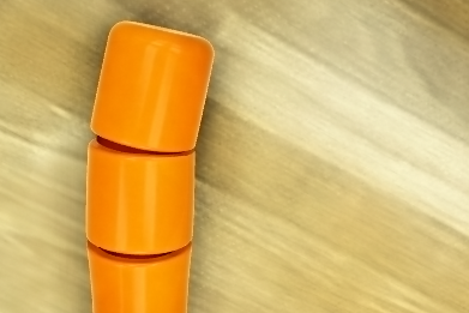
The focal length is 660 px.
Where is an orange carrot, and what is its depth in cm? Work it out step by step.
Pixel: (133, 185)
Edge pixels: (86, 198), (194, 198)
Apparent size = 194 − 86 = 108 px
True size ≈ 3.4 cm
Depth = focal length × true size / apparent size = 660 × 3.4 / 108 = 20.8 cm
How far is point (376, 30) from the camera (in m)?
0.21
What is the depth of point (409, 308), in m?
0.25
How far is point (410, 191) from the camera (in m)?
0.23
